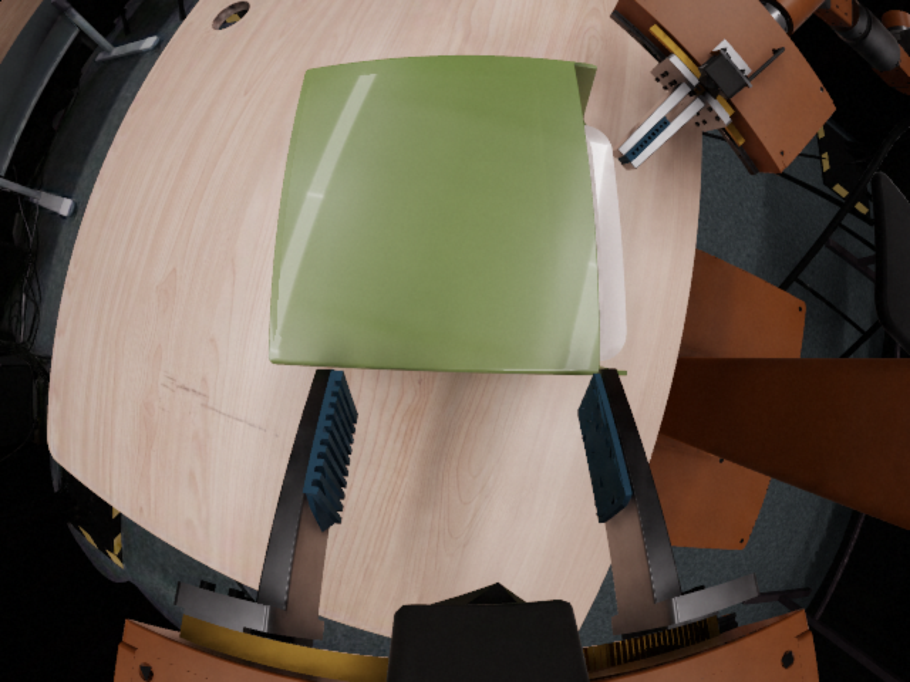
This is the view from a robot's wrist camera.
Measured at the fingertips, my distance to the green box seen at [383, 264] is 57 mm.
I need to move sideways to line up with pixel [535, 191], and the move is 27 mm to the right.
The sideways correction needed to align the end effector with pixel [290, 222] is 69 mm to the left.
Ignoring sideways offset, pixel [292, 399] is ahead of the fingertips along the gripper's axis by 83 mm.
